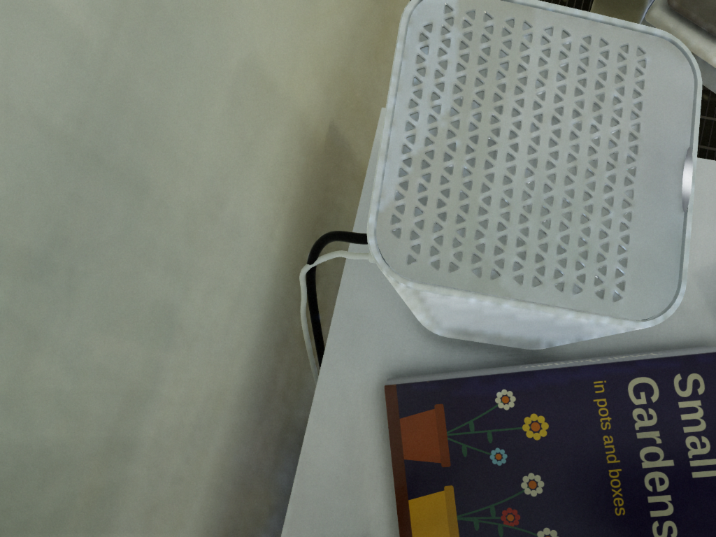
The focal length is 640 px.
Quick one: point (380, 454) nearer the lens than the white router at (529, 195)? True or false?
False
Quick one: point (663, 349) nearer the lens than point (464, 19)? True or false?
False
Quick one: point (638, 208) nearer the lens than point (349, 485)? True or false?
True
How much distance separates the camera from point (684, 208)? In meters, please.
Roughly 0.211 m
Camera-to-point (537, 287) range? In meters, please.
Roughly 0.201 m
what's the real distance the white router at (529, 195) to point (684, 208)
In meters, please.
Roughly 0.053 m
Give the 3D distance separating point (663, 349) and point (537, 287). In meters, please.
Roughly 0.220 m
